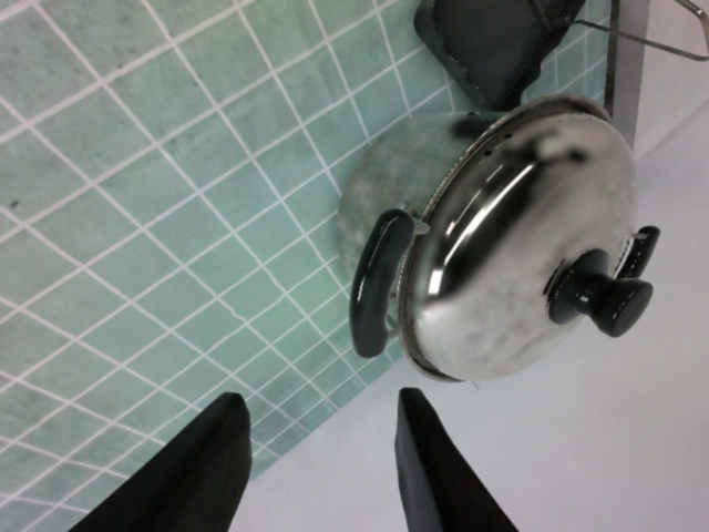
The camera is separated from point (430, 255) by 170 mm.
The photo places point (499, 193) at a depth of 156 mm.
Out of point (254, 476) and the silver pot @ (430, 150), the one further from the camera is point (254, 476).
Out of point (377, 459) and point (257, 36), closest to the camera is point (257, 36).
